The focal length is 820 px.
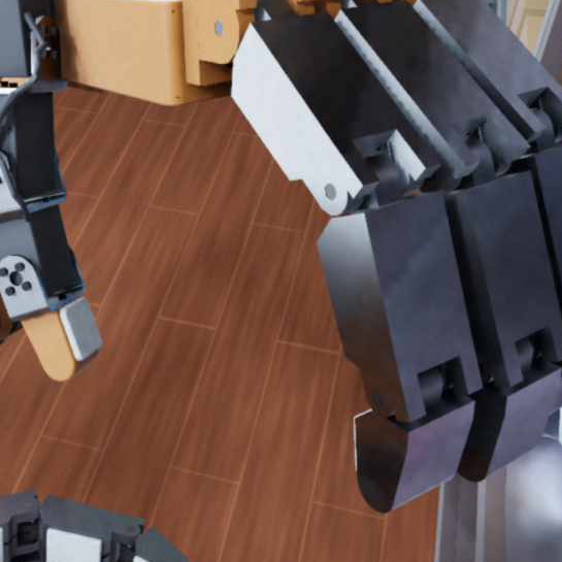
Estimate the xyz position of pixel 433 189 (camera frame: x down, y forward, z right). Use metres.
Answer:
(-0.029, 0.263, 0.046)

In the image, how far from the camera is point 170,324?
2.00 meters

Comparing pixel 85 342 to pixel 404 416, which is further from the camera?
pixel 85 342

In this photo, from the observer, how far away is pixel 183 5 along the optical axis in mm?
275

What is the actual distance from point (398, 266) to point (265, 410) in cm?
162.7

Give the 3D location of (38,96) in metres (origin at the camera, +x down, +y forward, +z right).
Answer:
(-0.077, 0.330, -0.101)

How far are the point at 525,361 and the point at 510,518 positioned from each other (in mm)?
1007

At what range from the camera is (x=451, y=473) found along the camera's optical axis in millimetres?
275

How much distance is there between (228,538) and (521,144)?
147.1 cm

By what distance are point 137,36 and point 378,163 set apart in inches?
4.14

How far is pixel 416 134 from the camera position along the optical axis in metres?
0.25

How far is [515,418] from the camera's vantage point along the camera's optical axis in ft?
0.90

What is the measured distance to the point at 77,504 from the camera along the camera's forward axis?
18.57 inches

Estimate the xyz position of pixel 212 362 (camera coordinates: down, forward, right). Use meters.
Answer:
(0.191, 1.924, -0.164)

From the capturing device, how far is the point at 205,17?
26.7 cm

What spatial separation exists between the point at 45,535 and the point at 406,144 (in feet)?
1.08

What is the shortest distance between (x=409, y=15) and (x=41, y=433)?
163.0 cm

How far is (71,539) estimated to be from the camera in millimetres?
452

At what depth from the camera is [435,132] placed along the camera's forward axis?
0.26m
